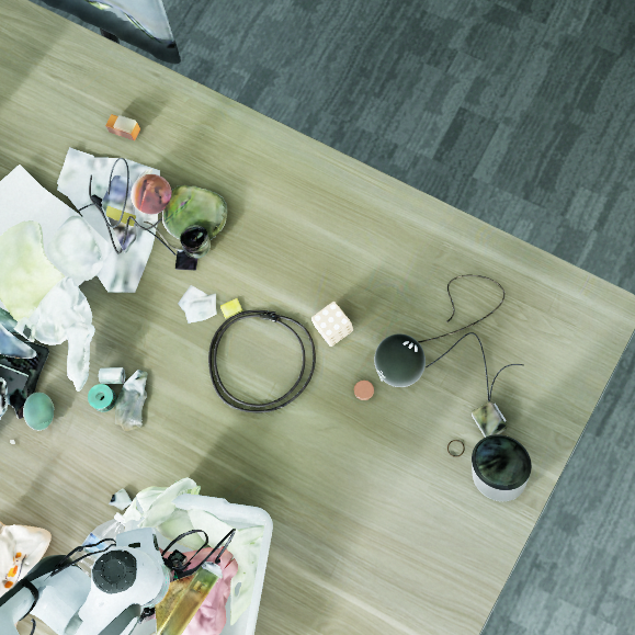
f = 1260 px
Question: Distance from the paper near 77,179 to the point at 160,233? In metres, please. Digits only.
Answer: 0.22

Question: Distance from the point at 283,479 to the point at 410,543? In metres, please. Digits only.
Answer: 0.27

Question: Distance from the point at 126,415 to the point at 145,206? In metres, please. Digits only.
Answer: 0.42

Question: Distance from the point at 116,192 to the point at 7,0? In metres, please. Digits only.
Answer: 0.55

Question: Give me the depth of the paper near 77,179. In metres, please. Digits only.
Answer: 2.65

